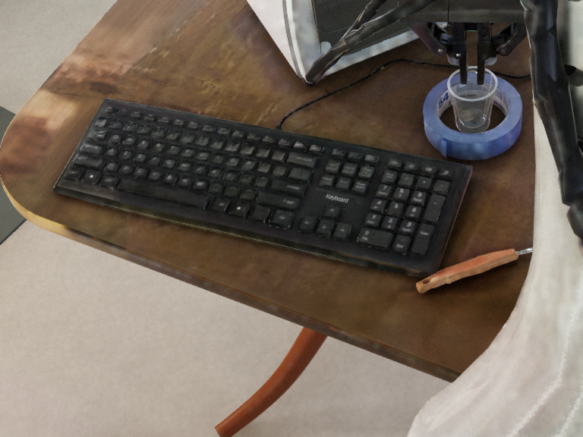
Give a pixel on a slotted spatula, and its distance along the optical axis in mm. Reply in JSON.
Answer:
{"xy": [441, 279], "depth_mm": 966}

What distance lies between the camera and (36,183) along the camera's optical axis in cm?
114.7

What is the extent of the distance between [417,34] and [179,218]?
12.53 inches

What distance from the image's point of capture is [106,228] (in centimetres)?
108.7

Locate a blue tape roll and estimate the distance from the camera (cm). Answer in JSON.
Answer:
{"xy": [501, 137], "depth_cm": 105.0}

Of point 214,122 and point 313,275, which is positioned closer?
point 313,275

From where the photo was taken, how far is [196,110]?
1185 mm

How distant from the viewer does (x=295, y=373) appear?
170.2cm

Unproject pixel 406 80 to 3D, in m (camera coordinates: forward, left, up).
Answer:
(1.163, -0.135, 0.161)

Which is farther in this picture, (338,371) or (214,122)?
(338,371)

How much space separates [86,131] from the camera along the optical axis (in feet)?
3.83

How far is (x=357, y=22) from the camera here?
896 millimetres

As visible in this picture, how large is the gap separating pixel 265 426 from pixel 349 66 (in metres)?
0.80

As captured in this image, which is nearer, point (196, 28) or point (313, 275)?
point (313, 275)

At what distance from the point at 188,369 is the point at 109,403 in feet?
0.51

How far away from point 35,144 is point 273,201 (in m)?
0.33

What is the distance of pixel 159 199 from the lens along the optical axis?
3.570ft

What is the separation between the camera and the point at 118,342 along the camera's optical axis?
1914mm

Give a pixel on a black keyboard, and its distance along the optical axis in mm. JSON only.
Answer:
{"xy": [417, 216], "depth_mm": 1009}

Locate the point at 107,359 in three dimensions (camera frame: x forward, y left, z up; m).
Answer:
(1.892, 0.351, -0.270)
